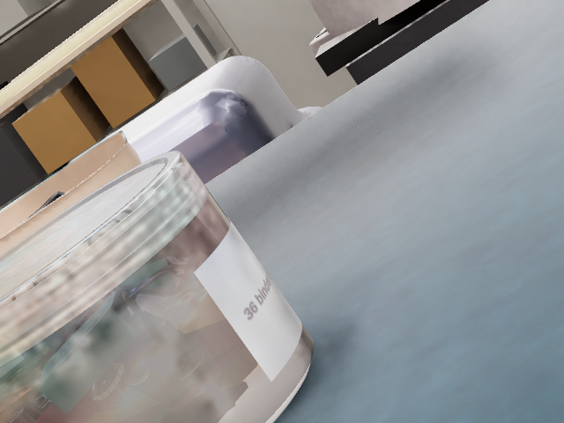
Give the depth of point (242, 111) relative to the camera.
1000 mm

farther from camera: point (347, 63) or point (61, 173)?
point (347, 63)

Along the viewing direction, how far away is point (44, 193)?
724 mm

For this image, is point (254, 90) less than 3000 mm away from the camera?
yes

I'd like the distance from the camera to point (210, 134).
993 mm

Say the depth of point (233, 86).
1028 mm

